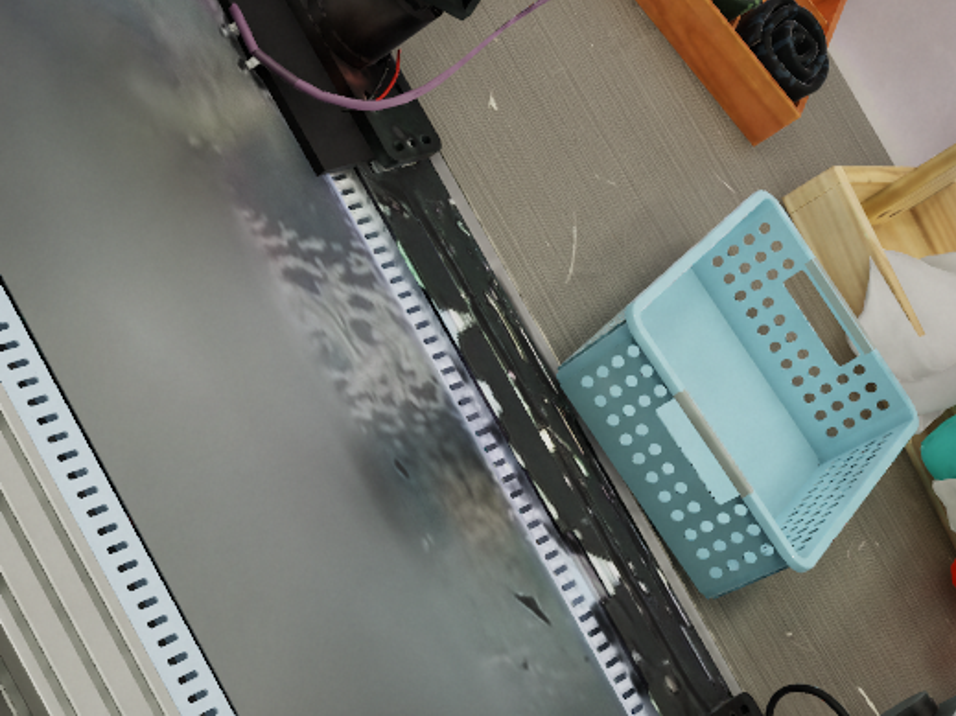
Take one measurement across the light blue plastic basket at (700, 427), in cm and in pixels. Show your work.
True size ≈ 21.1 cm
Edge pixels: (658, 278), (834, 537)
Apparent size = √((834 − 658)² + (537 − 278)²) = 313 px
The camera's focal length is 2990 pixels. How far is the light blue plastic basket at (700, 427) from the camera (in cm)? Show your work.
Distance from the camera = focal length × true size / apparent size = 2990 × 21.1 / 313 = 201.6 cm
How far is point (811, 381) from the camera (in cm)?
221.8
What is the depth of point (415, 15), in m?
1.936
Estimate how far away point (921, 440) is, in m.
2.357
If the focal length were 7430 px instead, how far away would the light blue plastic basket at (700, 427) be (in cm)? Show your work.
Distance from the camera = focal length × true size / apparent size = 7430 × 21.1 / 313 = 500.9 cm
